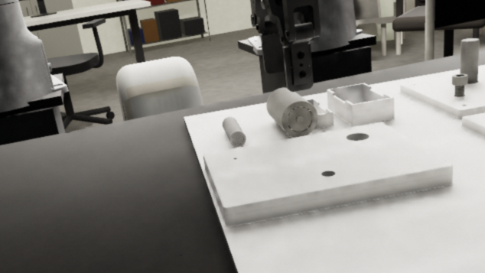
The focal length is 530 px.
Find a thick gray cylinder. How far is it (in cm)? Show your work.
Location: (303, 113)
Edge pixels: (279, 124), (304, 99)
Size in pixels = √((304 − 279)² + (124 − 99)²) = 35 px
Physical size ≈ 3.1 cm
Depth = focal length × physical size ÷ size in pixels = 530 × 3.1 ÷ 35 = 46.9 cm
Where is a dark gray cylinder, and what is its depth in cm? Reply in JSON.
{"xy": [471, 68], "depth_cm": 51.4}
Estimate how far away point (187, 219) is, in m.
0.368
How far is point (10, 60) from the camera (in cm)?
74.5
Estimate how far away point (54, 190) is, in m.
0.456
